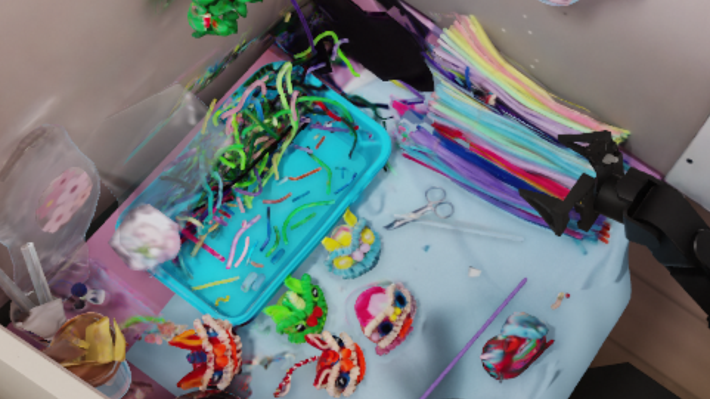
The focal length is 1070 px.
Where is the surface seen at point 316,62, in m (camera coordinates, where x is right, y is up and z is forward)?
(-0.059, 0.209, 1.635)

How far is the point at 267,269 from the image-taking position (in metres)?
1.528

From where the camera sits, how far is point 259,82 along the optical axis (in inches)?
57.67

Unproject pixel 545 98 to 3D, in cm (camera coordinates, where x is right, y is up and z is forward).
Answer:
(28.4, 15.1, 159.2)

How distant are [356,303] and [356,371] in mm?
98

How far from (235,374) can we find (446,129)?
1.571ft

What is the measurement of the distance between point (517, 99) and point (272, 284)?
1.516 ft

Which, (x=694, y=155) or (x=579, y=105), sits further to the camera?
(x=579, y=105)

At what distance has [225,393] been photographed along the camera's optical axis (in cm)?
143.6

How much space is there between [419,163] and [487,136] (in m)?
0.108

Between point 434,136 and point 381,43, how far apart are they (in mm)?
173

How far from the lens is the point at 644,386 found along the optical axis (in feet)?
6.638

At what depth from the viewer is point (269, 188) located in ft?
5.160

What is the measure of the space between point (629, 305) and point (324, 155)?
1.019 meters

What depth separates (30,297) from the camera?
4.589 feet

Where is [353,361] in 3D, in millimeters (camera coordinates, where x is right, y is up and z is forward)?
(-2, -218, 1448)

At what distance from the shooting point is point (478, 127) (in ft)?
5.201

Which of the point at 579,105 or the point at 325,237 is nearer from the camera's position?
the point at 325,237

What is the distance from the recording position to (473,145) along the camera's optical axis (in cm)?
160.6

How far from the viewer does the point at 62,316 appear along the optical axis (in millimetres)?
1419
